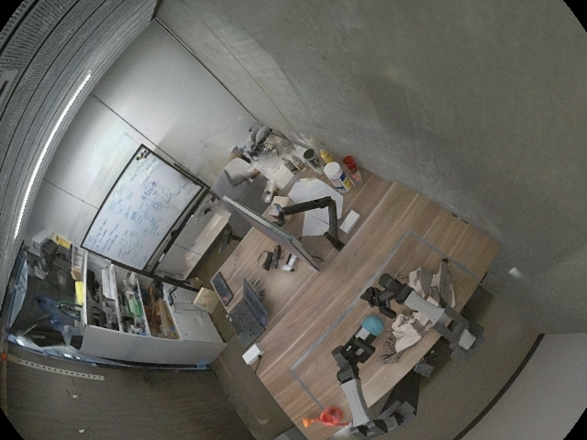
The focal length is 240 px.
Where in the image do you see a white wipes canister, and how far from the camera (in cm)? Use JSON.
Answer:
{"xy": [337, 177], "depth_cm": 146.5}

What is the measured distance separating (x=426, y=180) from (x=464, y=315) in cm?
127.5

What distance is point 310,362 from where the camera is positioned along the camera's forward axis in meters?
1.17

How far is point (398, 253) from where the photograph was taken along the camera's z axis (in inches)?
46.53

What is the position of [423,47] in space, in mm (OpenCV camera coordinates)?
(349, -465, 461)

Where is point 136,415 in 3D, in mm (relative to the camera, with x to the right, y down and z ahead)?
(-1310, 1631, 1210)

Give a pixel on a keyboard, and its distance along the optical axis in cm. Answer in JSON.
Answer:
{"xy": [217, 281], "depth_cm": 182.4}

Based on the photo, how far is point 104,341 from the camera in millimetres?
1393

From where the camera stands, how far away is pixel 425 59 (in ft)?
1.62

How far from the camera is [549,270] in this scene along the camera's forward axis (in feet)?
2.05

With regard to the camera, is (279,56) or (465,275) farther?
(279,56)

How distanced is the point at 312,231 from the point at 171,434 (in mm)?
2146

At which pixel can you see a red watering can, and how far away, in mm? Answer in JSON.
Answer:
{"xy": [336, 417], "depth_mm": 897}

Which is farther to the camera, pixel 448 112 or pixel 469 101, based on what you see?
pixel 448 112

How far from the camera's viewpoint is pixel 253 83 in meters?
1.59

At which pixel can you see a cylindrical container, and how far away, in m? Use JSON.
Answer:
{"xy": [319, 169], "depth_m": 1.700}

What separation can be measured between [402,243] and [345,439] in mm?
1848

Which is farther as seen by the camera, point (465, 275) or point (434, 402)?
point (434, 402)

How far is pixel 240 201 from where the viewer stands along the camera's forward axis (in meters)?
2.31

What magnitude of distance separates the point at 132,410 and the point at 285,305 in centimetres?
168.8

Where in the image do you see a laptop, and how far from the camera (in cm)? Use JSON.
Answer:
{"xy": [247, 311], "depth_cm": 157.7}

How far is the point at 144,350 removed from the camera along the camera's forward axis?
5.668ft
